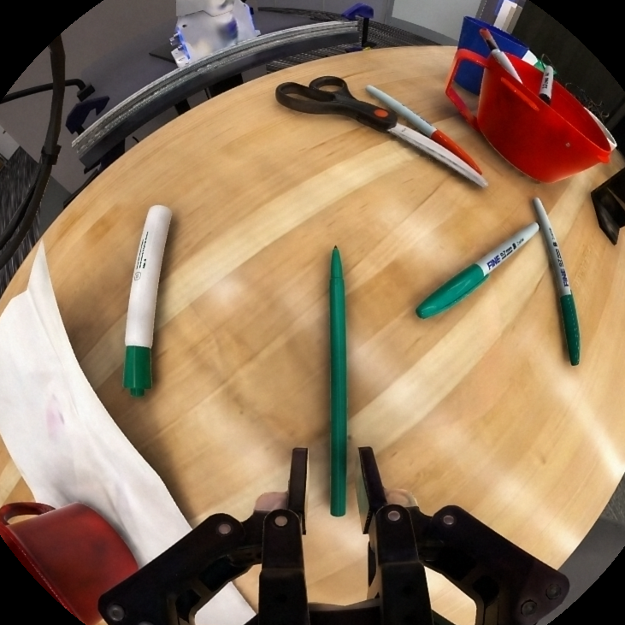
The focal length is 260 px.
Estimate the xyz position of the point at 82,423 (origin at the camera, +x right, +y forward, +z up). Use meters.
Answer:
(-0.152, 0.116, -0.072)

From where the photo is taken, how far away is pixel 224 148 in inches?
6.91

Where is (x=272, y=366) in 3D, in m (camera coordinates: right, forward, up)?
(-0.021, 0.135, -0.028)

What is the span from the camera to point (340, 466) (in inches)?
4.47

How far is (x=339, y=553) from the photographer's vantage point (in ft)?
0.350

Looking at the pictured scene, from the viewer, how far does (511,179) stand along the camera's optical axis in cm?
16.6

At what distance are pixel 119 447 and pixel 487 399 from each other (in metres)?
0.215

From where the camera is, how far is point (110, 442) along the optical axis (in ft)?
0.353

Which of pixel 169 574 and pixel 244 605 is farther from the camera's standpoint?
pixel 244 605

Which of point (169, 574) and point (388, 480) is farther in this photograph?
point (388, 480)

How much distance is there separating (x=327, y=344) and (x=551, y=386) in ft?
0.529

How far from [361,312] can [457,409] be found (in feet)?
0.258

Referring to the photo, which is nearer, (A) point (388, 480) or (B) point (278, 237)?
(A) point (388, 480)

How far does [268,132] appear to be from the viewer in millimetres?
178

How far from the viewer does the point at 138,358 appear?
122mm

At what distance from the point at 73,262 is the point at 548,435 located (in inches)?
15.36

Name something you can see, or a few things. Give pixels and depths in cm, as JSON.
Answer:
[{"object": "scissors", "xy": [331, 102], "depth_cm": 16.5}, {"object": "large red container", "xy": [511, 106], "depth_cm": 11.5}, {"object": "green writing utensil", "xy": [339, 450], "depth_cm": 11.6}, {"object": "white marker", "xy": [136, 321], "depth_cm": 12.5}]

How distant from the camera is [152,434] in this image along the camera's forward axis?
0.414 ft
